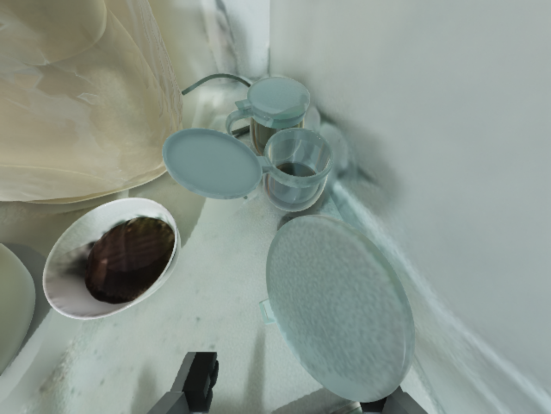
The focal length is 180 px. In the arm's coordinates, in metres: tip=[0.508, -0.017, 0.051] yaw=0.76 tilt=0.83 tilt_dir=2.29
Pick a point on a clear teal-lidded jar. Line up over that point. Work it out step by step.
Clear teal-lidded jar: pixel (219, 172)
Where the gripper would land: (275, 329)
Error right in the image ≈ -0.055 m
Error up in the image ≈ 0.129 m
Image right, in the arm's axes = (cos(yaw), sin(yaw)) = (cos(0.76), sin(0.76)) = (0.725, 0.689)
Image up, in the arm's axes = (-sin(yaw), cos(yaw)) = (-0.689, 0.725)
Move = error right * image right + error up * image up = -0.055 * (0.725, 0.689) + 0.129 * (-0.689, 0.725) = (-0.129, 0.056) m
Goal = tip + move = (0.508, -0.017) + (-0.129, 0.056) = (0.379, 0.039) m
Length of the move = sqrt((-0.129)^2 + 0.056^2) = 0.141 m
Lined up to begin with (within 0.02 m)? 0.141 >= 0.02, so no
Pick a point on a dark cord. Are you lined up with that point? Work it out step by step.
Dark cord: pixel (201, 81)
Where the gripper would land: (275, 329)
Error right in the image ≈ -0.146 m
Error up in the image ≈ 0.408 m
Image right, in the arm's axes = (cos(yaw), sin(yaw)) = (cos(0.76), sin(0.76)) = (0.725, 0.689)
Image up, in the arm's axes = (-sin(yaw), cos(yaw)) = (-0.689, 0.725)
Move = error right * image right + error up * image up = -0.146 * (0.725, 0.689) + 0.408 * (-0.689, 0.725) = (-0.387, 0.195) m
Goal = tip + move = (0.508, -0.017) + (-0.387, 0.195) = (0.121, 0.178) m
Length of the move = sqrt((-0.387)^2 + 0.195^2) = 0.433 m
Lined up (within 0.02 m)? 0.433 >= 0.02, so no
